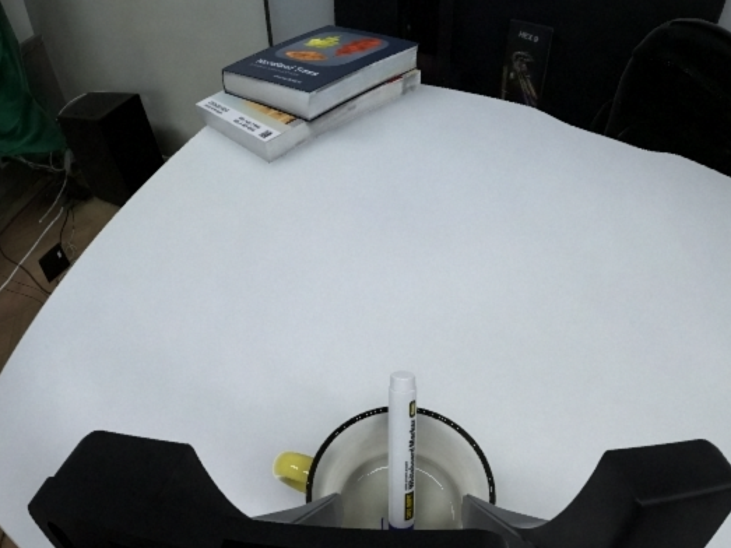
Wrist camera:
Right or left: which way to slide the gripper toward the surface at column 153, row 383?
left
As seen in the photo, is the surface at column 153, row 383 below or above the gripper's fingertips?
above
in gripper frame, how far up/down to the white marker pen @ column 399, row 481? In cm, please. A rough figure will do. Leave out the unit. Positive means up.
-4
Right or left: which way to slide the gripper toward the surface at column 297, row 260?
left
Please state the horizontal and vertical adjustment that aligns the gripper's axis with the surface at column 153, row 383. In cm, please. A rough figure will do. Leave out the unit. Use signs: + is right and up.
-22, -6
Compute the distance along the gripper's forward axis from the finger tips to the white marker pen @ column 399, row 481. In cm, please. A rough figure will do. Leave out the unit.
5
